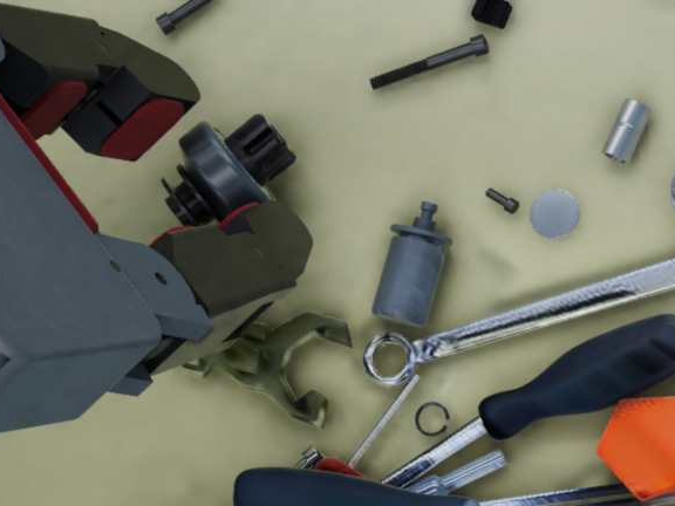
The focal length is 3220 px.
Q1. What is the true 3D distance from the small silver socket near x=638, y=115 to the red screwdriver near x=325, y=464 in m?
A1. 0.19 meters

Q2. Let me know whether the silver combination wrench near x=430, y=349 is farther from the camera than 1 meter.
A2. Yes

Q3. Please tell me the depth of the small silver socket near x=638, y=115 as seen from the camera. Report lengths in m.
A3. 1.30 meters

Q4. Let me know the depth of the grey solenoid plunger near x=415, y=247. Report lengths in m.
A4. 1.30 meters

